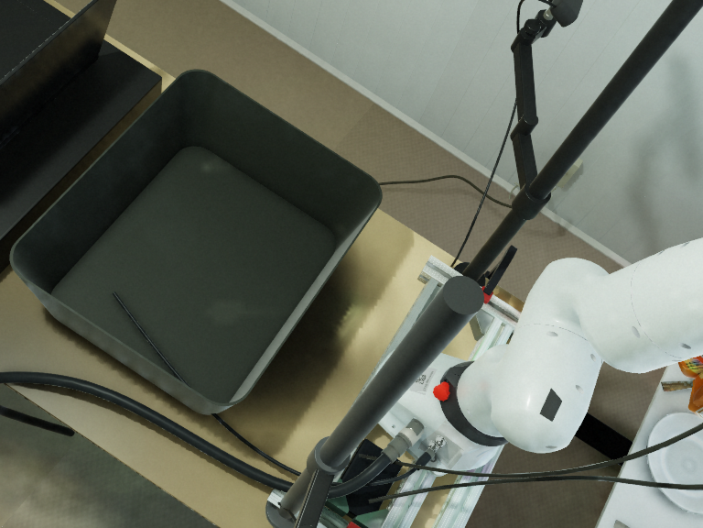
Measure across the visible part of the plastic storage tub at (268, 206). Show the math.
Real size ≈ 46.2 cm
Opposite edges: (107, 353), (274, 112)
Size in pixels = √((274 - 107)² + (353 - 112)²) = 293 px
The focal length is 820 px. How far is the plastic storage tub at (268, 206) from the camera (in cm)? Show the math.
Depth = focal length · real size / size in pixels = 820 · 46.2 / 293 = 129.3 cm
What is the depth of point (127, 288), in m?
1.302
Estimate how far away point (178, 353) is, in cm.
127.6
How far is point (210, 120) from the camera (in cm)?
139.5
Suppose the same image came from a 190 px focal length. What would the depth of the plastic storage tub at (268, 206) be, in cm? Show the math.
Depth = focal length · real size / size in pixels = 190 · 46.2 / 293 = 30.0 cm
